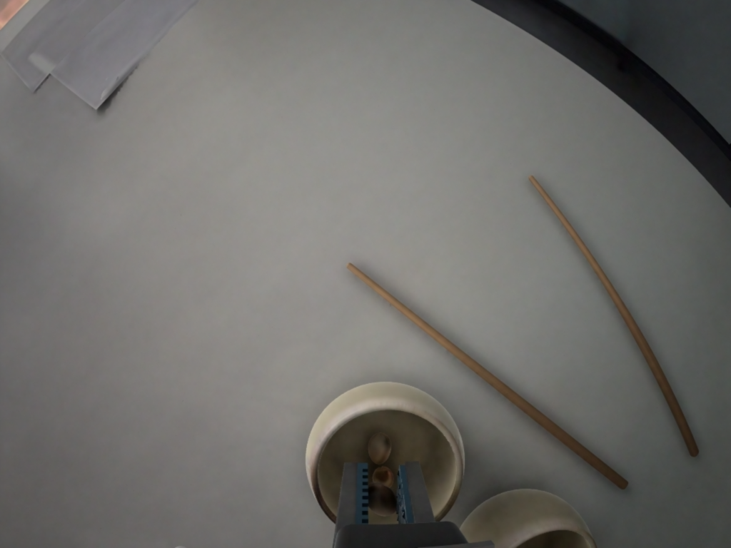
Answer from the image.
the pistachio @ <382, 441> z distance from camera - 7.4 in
spatial distance the loose sheet @ <115, 59> to the pistachio @ <382, 441> - 15.6 in
the wooden chopstick @ <656, 365> / the surface at <69, 324> distance - 16.4 in
range the surface at <716, 311> to the surface at <311, 363> - 12.5 in
the wooden chopstick @ <656, 365> depth from viewpoint - 8.0 in
the surface at <716, 311> distance from viewpoint - 8.5 in
the loose sheet @ <115, 59> z-depth - 10.7 in
